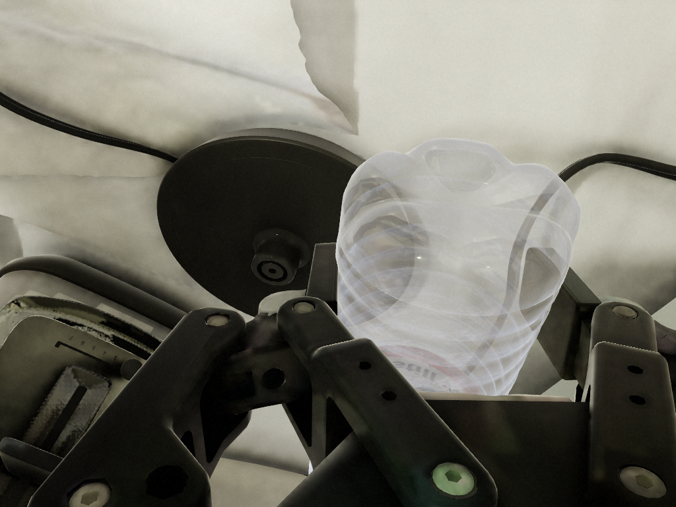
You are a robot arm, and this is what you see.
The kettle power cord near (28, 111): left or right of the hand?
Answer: left
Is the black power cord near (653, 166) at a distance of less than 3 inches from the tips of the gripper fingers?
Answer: no
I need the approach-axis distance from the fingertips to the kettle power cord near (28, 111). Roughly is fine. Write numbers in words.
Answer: five inches
